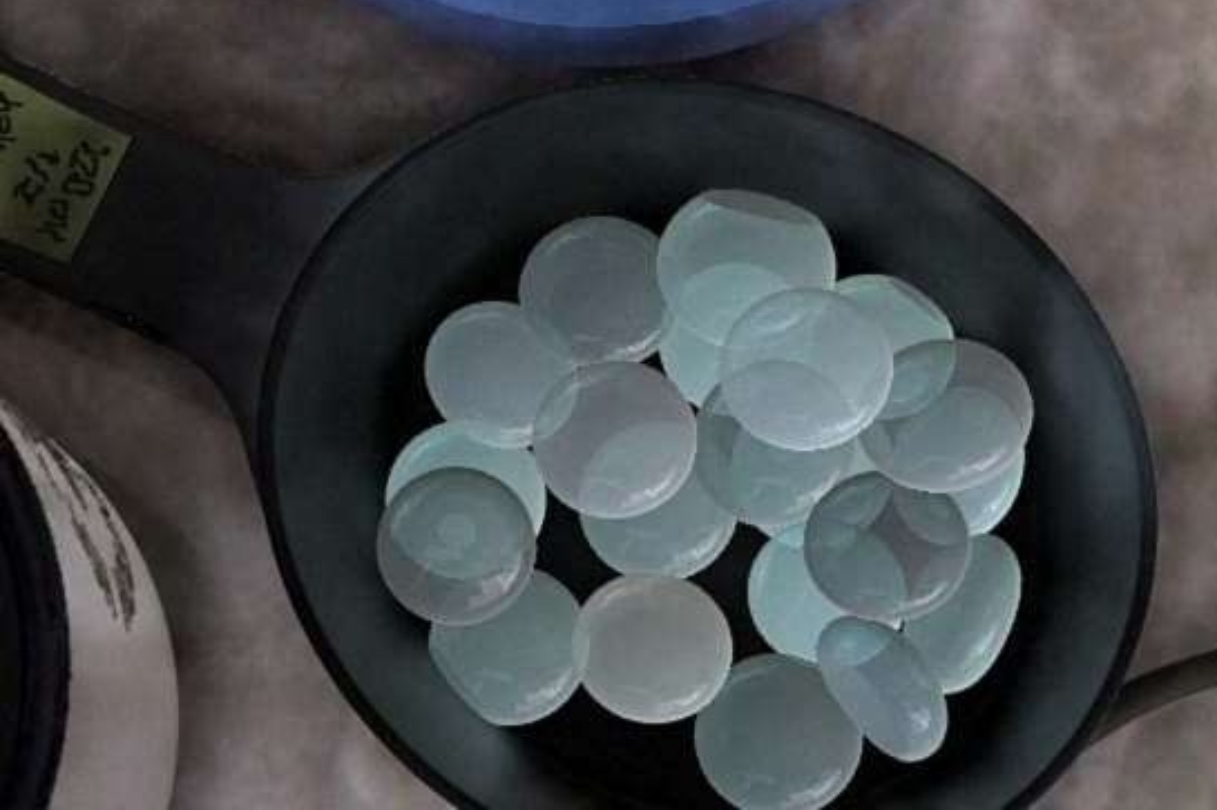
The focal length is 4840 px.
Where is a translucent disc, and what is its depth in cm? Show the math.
Position in the image: (782, 349)
Edges: (719, 369), (892, 369)
Apparent span = 892 - 719 = 173 px
Actual span ≈ 1.8 cm
Depth = focal length × actual span / apparent span = 4840 × 1.8 / 173 = 50.4 cm
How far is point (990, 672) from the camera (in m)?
0.520
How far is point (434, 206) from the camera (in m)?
0.504
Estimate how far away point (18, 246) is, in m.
0.494
